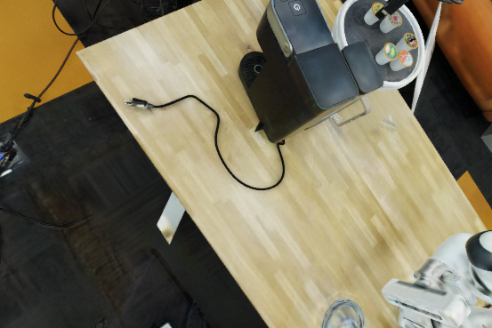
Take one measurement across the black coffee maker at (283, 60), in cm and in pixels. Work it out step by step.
True size ~ 30.0 cm
Edges: (262, 15), (314, 126)
Apparent size = sqrt((314 - 262)**2 + (126 - 15)**2) = 123 px
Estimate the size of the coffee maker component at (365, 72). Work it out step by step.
True size ~ 12.1 cm
Edges: (353, 43), (373, 91)
Apparent size = sqrt((373 - 353)**2 + (91 - 43)**2) = 52 px
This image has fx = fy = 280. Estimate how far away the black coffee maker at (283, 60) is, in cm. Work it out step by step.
Depth = focal length * true size / apparent size = 280 * 30.0 / 123 = 68.3 cm
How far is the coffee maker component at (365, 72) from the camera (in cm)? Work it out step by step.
Depth = focal length * true size / apparent size = 280 * 12.1 / 52 = 65.2 cm
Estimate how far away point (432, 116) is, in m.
2.12
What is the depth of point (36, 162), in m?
1.31
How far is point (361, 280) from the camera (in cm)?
90.5
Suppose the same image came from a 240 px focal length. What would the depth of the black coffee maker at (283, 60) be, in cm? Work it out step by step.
Depth = focal length * true size / apparent size = 240 * 30.0 / 123 = 58.5 cm
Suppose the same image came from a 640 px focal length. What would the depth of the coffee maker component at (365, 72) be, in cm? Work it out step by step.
Depth = focal length * true size / apparent size = 640 * 12.1 / 52 = 148.9 cm
